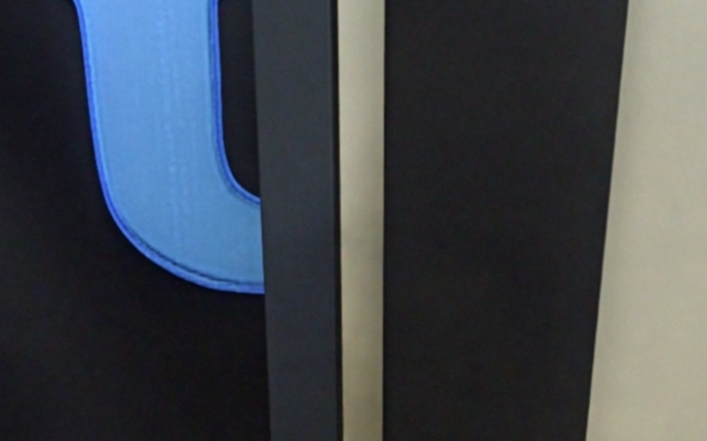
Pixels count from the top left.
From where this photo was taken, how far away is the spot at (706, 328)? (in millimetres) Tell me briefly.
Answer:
128 millimeters or so.
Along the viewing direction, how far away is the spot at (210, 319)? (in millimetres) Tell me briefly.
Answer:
That's 659 millimeters.
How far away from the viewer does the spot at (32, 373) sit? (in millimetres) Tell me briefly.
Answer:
Looks like 764 millimeters.
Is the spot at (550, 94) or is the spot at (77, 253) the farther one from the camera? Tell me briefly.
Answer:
The spot at (77, 253) is deeper.
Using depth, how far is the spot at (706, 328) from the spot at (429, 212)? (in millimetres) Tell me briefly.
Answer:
About 60 millimeters, straight-line.
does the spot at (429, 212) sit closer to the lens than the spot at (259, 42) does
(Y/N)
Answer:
Y.
